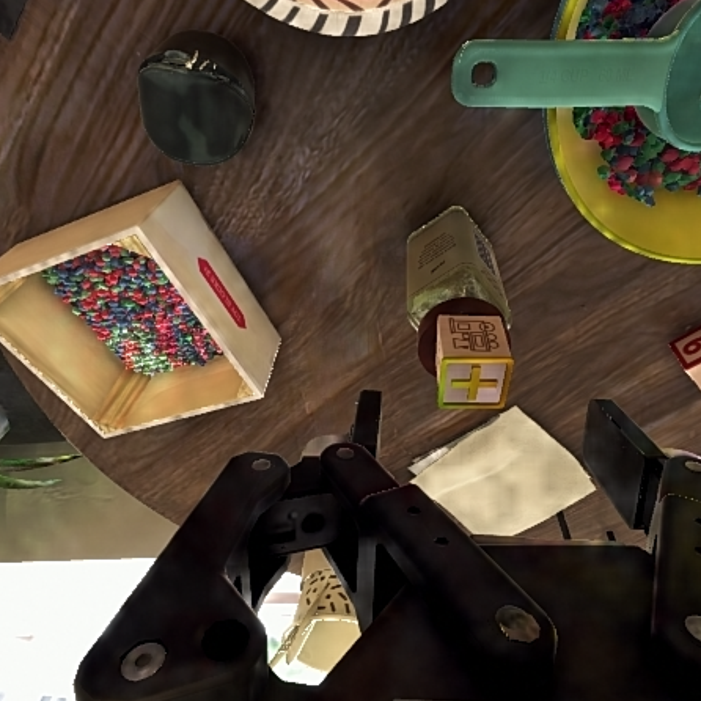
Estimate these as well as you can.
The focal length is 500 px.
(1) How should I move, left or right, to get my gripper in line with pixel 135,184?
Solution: Left.
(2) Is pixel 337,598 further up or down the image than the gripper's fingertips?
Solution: Down.
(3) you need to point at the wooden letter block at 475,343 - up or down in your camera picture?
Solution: Up.
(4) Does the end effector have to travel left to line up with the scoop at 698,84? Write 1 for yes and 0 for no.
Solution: 0
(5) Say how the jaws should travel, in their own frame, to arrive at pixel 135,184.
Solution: 7.3 inches left, 3.0 inches up, 6.4 inches forward.
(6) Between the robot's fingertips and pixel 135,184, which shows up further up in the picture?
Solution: Pixel 135,184.
